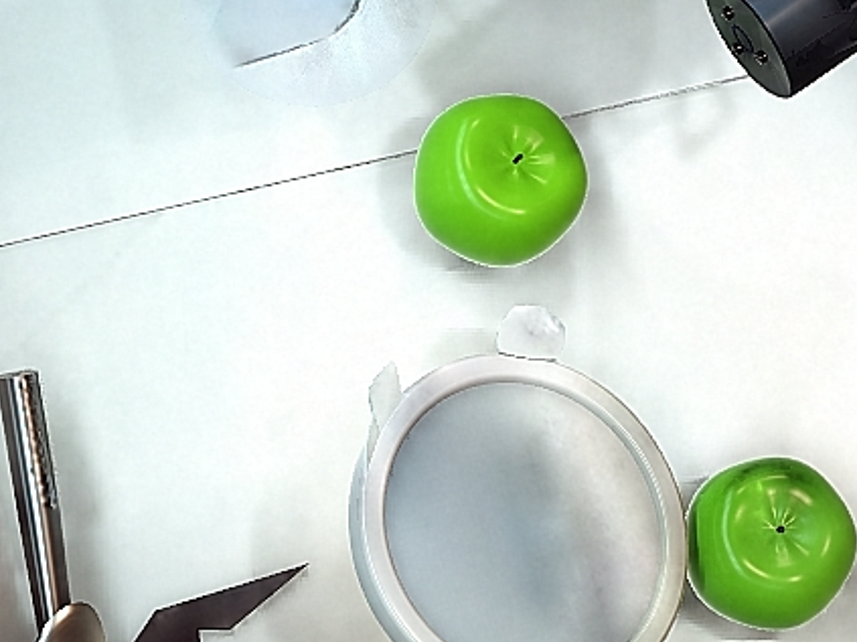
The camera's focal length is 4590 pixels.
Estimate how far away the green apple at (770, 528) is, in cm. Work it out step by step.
Actual size: about 7.9 cm
Endpoints: (768, 457), (774, 629)
Apparent size = sqrt((774 - 768)^2 + (629 - 457)^2) = 172 px
Distance = focal length * actual size / apparent size = 4590 * 7.9 / 172 = 210.8 cm
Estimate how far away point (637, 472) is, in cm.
208.5
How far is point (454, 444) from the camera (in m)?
2.05
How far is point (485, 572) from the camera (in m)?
2.04
